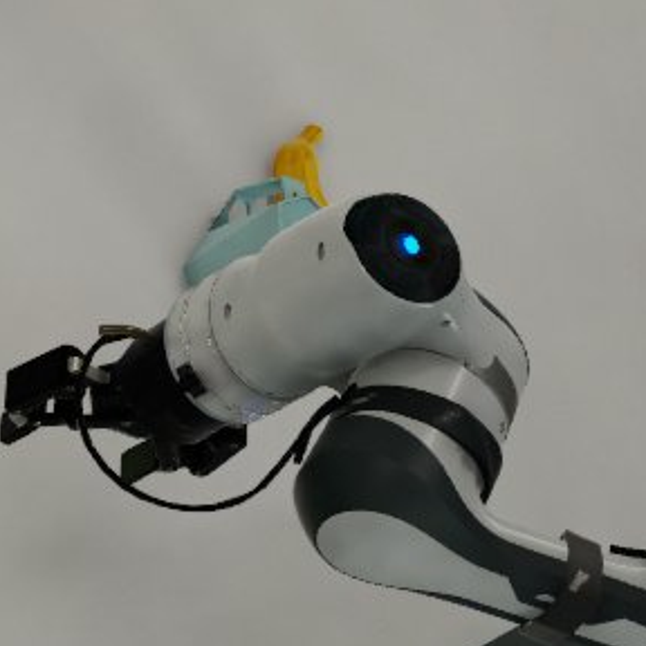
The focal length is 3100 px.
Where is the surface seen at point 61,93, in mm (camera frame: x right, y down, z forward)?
(-200, -176, 2373)

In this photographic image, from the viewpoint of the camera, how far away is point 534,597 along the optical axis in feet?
5.72

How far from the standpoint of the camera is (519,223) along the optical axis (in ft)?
8.70

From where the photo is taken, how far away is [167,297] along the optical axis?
93.00 inches

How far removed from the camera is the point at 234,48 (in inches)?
98.85

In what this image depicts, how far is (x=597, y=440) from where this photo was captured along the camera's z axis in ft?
8.56

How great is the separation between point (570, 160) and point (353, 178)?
26.6 centimetres

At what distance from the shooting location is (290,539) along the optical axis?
2.35m

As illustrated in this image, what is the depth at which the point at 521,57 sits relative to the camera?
2.73 meters

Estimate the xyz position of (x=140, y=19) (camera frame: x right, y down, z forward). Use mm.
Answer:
(-145, -240, 2456)

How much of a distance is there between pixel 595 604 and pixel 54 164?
75.5cm

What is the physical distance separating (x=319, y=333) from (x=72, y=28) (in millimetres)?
730

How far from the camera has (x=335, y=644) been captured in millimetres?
2337

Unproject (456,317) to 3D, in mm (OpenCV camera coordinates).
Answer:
(75, -3, 1746)

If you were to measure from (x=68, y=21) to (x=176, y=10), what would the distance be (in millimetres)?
114

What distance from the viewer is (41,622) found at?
217.0 cm

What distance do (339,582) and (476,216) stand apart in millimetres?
402
